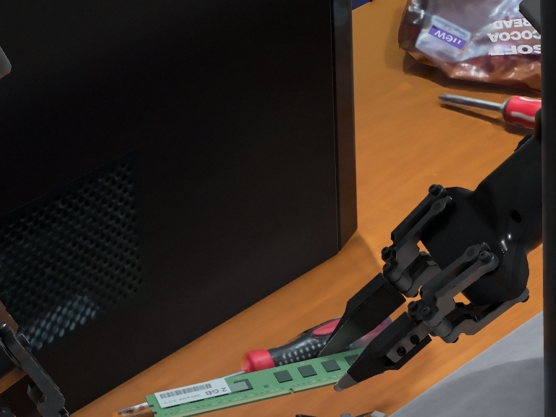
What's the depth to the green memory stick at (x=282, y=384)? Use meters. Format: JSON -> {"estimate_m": 1.12}
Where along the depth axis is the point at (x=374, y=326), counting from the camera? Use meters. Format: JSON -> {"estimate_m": 1.14}
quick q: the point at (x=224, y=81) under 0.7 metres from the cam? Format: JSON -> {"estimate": false}
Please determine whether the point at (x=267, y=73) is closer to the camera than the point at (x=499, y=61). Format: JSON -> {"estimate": true}
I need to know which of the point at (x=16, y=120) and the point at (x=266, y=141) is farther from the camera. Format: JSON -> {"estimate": "point at (x=266, y=141)"}
